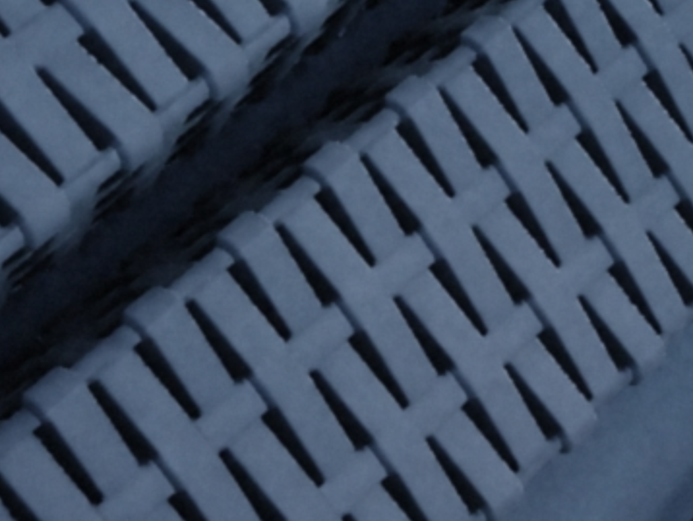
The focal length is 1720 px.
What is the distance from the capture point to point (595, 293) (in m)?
0.267

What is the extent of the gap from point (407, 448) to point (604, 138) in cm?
6.2

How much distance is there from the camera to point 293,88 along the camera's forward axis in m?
0.332

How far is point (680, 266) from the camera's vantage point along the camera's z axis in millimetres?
276

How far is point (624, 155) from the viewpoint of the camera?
274mm

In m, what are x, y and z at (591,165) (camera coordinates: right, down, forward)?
(0.039, -0.015, 0.270)

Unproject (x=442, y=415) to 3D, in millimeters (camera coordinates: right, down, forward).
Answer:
(14, 23, 250)

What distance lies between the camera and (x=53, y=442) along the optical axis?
224mm

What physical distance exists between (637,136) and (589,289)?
2.8cm

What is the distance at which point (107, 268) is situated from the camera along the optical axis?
303 millimetres

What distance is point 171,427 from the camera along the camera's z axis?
0.751 ft

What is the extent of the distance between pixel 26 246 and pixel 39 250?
0.058ft

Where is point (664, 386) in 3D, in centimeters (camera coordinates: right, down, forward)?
(6.8, 2.7, 36.7)

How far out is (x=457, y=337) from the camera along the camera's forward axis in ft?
0.829

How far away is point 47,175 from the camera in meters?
0.223

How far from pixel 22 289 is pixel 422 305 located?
0.257ft

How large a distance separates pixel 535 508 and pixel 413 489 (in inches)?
4.01
